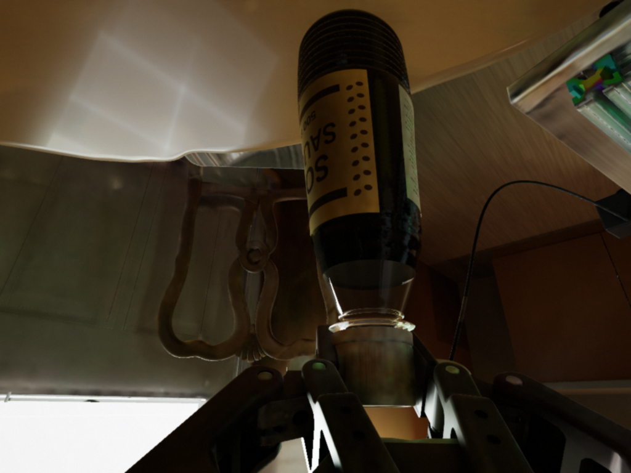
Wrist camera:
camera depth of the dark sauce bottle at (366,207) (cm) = 14
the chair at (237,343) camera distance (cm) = 88
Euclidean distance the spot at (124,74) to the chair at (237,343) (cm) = 71
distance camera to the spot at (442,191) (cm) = 179
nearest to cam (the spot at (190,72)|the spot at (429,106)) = spot at (190,72)
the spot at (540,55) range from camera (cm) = 110
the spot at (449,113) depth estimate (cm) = 132
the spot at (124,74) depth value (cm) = 31
